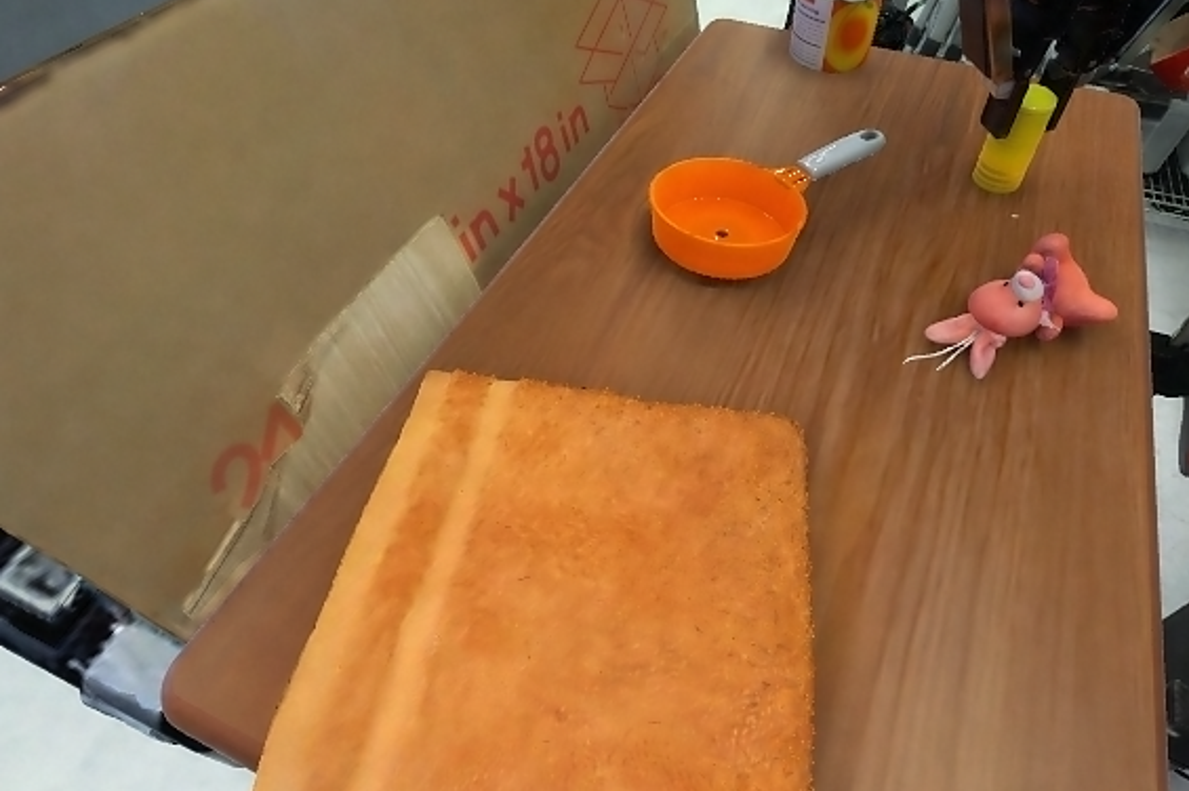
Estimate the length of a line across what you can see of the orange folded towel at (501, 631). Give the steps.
Actual size ≈ 16.6 cm
Opposite edges: (324, 607), (812, 673)
Apparent size = √((812 - 324)² + (673 - 607)²) = 492 px
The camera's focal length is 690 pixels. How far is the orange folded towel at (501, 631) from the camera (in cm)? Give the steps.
Depth = focal length · actual size / apparent size = 690 · 16.6 / 492 = 23.3 cm
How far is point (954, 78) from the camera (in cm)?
53.7
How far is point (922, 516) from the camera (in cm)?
29.7
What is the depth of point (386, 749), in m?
0.22
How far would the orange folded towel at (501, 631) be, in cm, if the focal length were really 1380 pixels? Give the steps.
Depth = focal length · actual size / apparent size = 1380 · 16.6 / 492 = 46.6 cm
